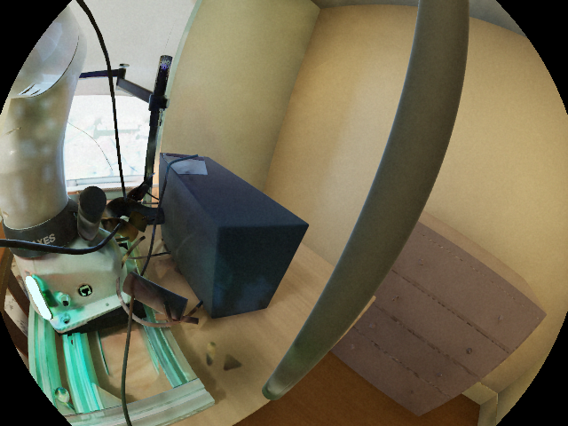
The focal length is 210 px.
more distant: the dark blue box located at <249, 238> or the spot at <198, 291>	spot at <198, 291>
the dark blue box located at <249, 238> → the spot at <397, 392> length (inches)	55.2
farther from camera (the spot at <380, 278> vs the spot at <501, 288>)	spot at <501, 288>
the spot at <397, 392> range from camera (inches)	30.7
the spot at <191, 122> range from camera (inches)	49.4
